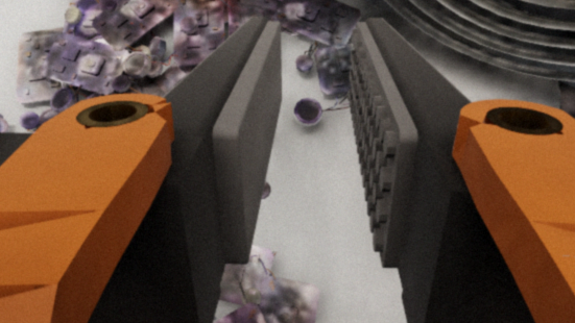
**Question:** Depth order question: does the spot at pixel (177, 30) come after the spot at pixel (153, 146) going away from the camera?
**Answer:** Yes

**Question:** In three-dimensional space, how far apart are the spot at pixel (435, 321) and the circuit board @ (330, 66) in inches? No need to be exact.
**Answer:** I'd say 4 inches.

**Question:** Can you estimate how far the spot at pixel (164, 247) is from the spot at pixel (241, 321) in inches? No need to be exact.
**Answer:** I get 3 inches.

